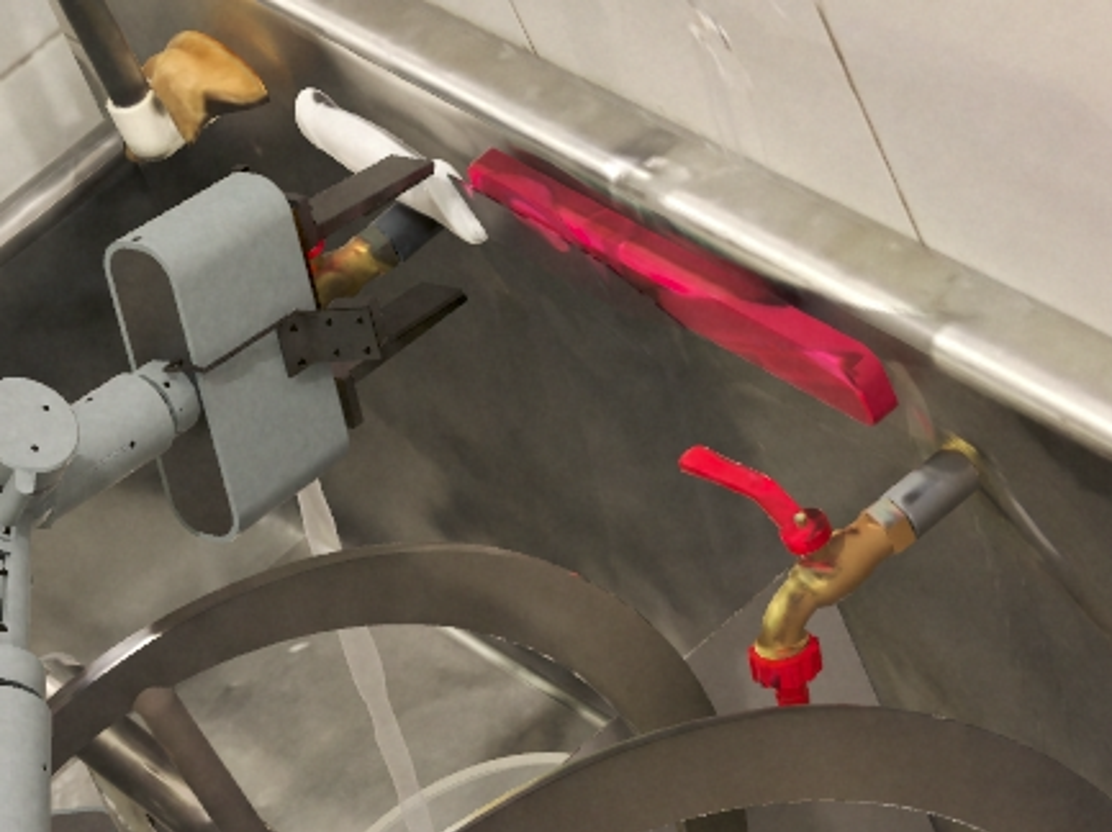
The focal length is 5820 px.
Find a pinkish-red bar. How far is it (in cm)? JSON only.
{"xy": [838, 363], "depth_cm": 265.6}
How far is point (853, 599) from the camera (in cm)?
289.4
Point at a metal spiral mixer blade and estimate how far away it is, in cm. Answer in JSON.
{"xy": [414, 584], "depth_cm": 272.2}
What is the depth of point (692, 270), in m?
2.74
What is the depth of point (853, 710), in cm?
252.3
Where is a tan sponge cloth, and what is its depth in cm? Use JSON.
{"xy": [206, 65], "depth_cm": 304.0}
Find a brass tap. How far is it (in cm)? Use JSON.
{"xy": [928, 491], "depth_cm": 263.2}
